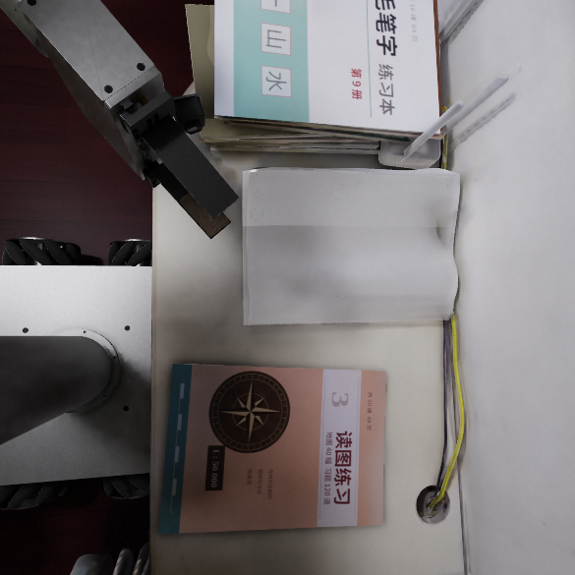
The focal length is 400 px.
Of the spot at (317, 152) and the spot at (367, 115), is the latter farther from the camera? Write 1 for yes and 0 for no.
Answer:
0
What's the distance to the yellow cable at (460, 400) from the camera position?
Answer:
56.8 centimetres
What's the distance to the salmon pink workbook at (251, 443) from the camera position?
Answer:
52.5 centimetres
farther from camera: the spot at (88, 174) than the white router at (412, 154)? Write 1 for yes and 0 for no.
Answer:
1
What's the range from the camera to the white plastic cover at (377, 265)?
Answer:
57.2 centimetres
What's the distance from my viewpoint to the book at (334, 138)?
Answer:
56.9 centimetres
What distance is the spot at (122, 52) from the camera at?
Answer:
26.9 centimetres
